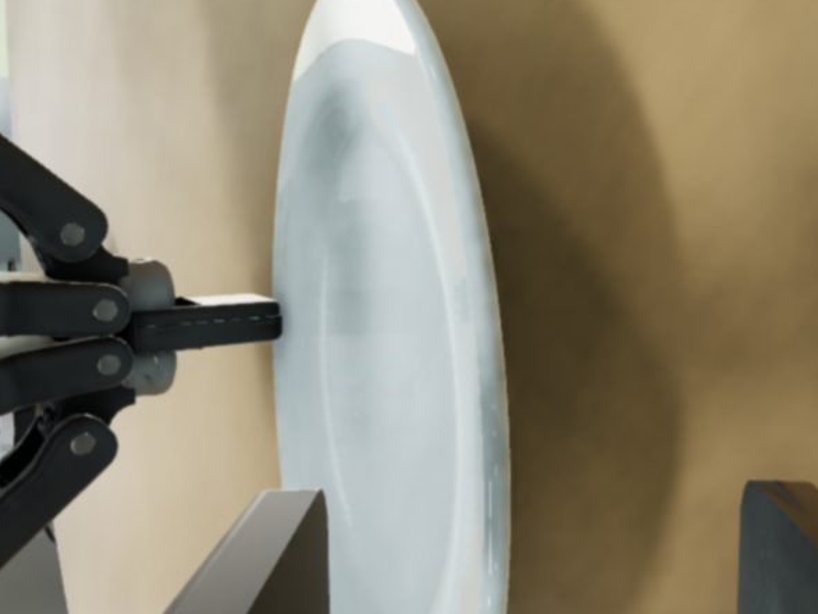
To face the spot at (370, 61) head-on, the hand should translate 0.02 m to the left and 0.06 m up.
Distance from the fingertips to the white plate @ (399, 471): 0.07 m.
To land the fingertips on the spot at (660, 350), translate the gripper 0.02 m to the right, 0.02 m up and 0.03 m forward.
The spot at (488, 579) sits 0.01 m from the gripper's fingertips.
The forward offset of the spot at (370, 61) from the gripper's fingertips along the tool axis is 0.06 m.
